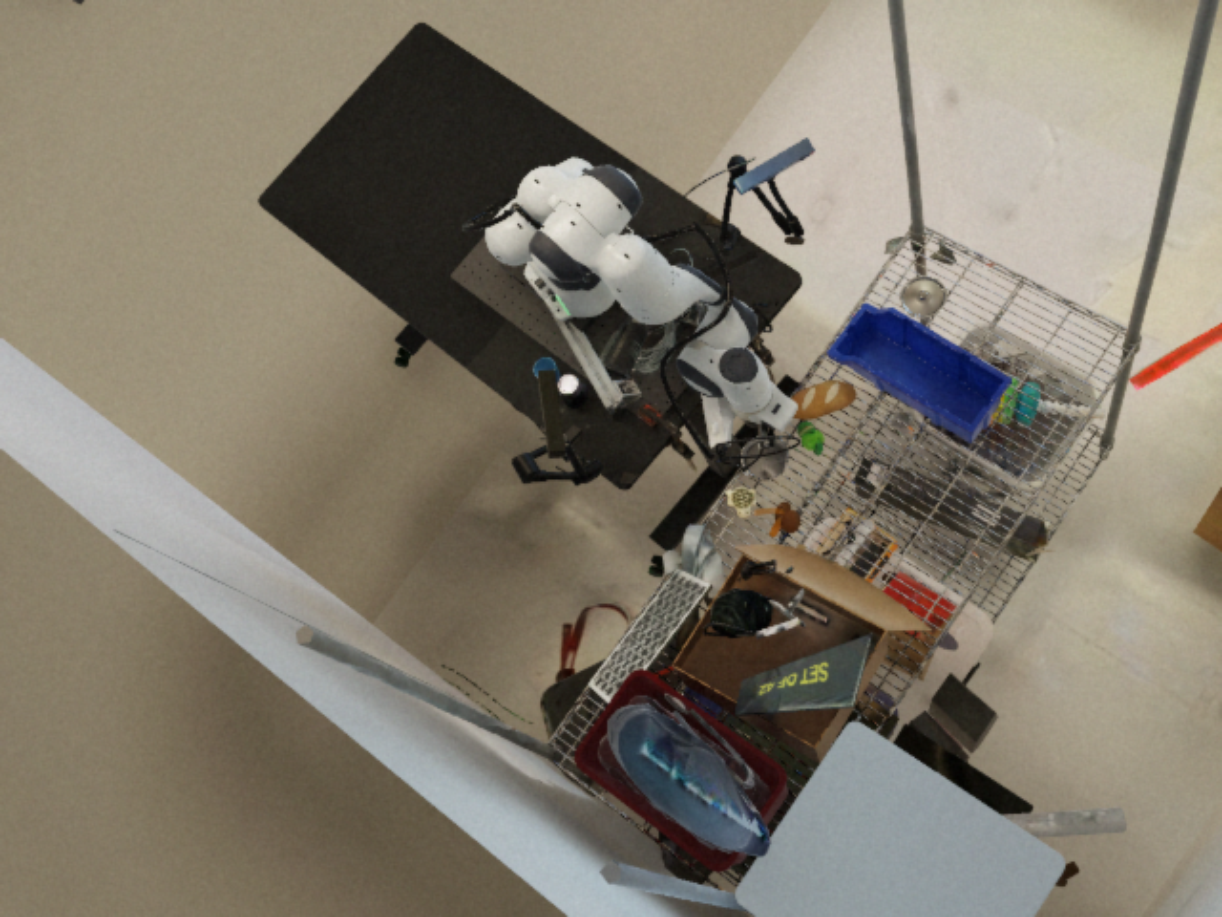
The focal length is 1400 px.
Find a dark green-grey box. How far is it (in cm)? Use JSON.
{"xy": [776, 690], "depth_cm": 247.1}
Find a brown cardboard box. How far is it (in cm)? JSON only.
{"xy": [841, 585], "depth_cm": 271.1}
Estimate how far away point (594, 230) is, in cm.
234.8
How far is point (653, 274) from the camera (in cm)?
236.6
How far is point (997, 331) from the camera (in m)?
3.336
